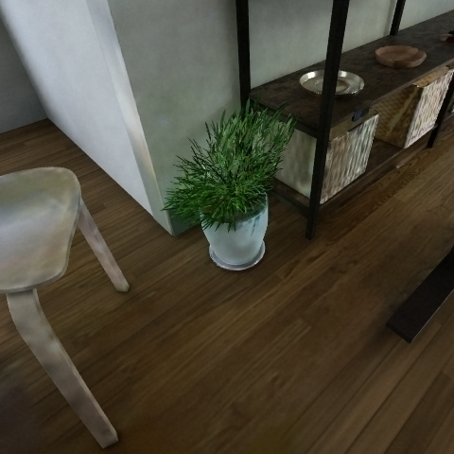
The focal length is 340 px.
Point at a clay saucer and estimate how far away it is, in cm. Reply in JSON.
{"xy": [402, 58], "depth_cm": 124.6}
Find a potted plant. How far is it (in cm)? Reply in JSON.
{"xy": [231, 240], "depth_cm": 97.9}
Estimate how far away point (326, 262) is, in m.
1.11
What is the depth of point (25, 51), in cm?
154.2
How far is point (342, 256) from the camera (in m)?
1.13
